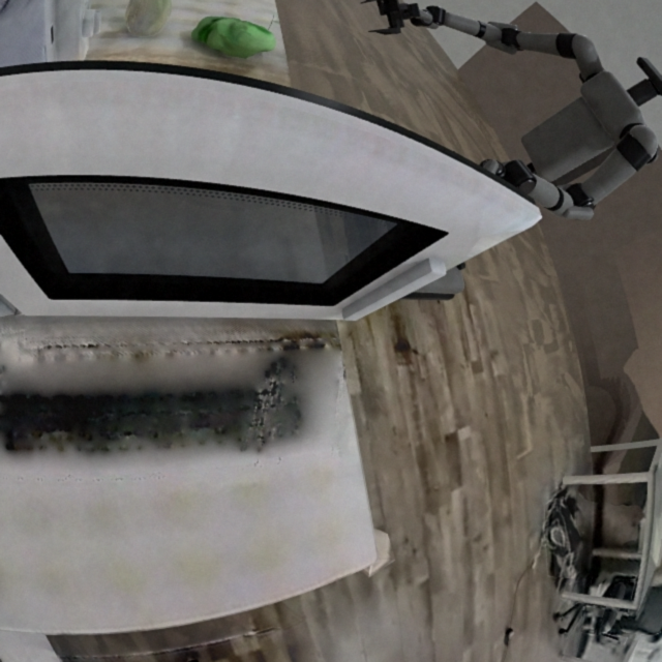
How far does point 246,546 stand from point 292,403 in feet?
0.520

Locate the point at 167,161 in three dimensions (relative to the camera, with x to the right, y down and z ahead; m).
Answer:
(-0.062, -0.064, 0.103)

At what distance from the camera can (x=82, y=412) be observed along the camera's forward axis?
239 millimetres

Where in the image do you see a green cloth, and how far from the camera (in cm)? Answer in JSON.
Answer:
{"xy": [250, 39], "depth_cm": 37.7}

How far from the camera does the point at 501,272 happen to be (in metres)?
2.018

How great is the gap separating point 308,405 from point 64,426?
0.821 feet

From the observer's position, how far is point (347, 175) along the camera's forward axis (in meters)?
0.130

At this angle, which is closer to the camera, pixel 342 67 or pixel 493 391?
pixel 493 391

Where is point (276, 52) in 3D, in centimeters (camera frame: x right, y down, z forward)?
(-10.6, -54.2, 48.2)

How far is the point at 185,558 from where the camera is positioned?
0.806 feet

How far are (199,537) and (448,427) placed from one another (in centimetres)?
139.4

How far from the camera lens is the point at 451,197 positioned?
151 millimetres

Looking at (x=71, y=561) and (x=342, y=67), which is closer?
(x=71, y=561)

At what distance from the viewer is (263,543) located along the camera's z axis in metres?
0.285

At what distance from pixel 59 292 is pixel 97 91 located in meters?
0.210

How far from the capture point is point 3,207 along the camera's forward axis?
10.3cm

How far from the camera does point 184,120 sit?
8.7cm
